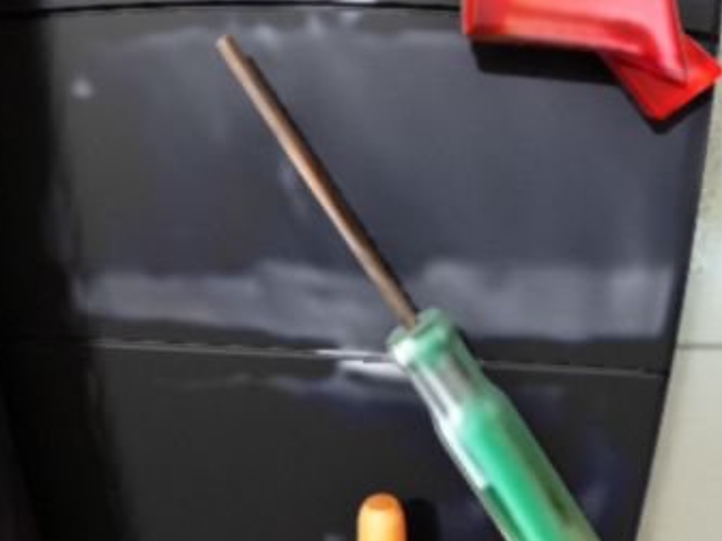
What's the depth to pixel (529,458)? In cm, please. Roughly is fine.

13 cm

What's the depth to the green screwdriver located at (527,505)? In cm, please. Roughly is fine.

13 cm

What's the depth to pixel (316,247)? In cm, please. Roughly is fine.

14 cm

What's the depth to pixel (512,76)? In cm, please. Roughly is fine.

13 cm

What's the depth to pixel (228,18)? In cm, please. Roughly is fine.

13 cm

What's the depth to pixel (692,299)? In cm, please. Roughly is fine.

50 cm

